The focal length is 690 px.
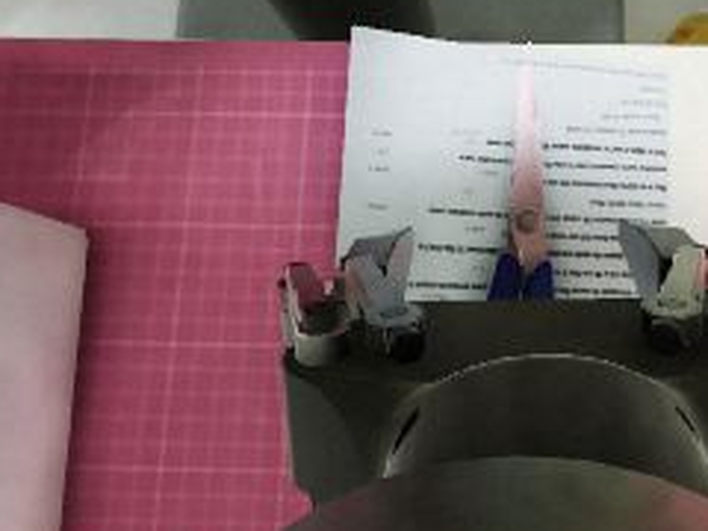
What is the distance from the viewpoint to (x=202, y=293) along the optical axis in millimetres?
324

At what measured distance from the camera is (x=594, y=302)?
0.142 metres

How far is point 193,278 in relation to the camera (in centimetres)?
32.5

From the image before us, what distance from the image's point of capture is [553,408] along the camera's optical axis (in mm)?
84

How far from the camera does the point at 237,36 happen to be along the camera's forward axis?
868mm

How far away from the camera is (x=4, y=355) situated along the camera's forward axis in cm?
28.2

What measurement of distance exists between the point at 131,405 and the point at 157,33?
97.5 cm

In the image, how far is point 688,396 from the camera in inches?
4.13

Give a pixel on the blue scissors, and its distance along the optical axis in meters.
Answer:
(532, 202), 0.286 meters

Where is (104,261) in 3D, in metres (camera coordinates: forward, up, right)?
(0.334, 0.006, -0.103)

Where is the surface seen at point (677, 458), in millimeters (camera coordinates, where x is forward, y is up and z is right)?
(79, -22, 39)

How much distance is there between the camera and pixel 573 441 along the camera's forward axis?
7.8 centimetres
